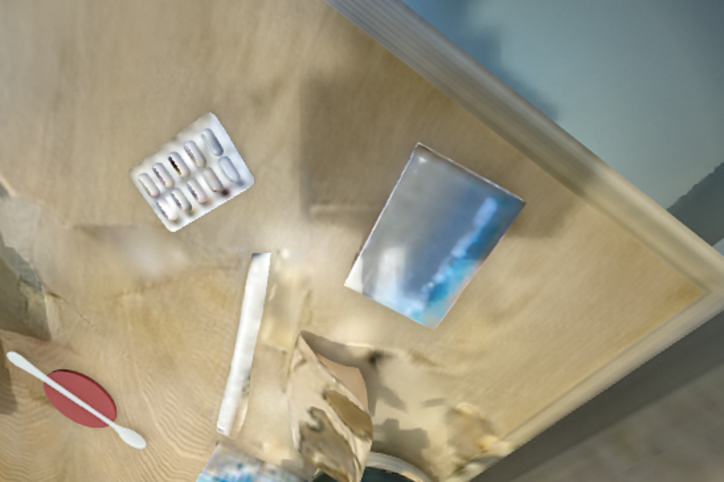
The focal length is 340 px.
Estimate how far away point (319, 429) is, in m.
0.331
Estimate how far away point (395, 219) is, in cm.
21.6
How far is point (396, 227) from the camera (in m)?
0.218
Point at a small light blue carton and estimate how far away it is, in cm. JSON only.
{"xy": [241, 477], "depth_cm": 36.6}
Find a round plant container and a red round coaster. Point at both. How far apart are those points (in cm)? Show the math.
Round plant container: pixel (418, 476), depth ≈ 34.3 cm
Red round coaster: pixel (88, 391), depth ≈ 38.1 cm
Difference across the image ≈ 37.4 cm
Depth difference = 38.1 − 34.3 = 3.8 cm
Total distance = √(difference across the image² + depth difference²) = √(37.4² + 3.8²) = 37.6 cm
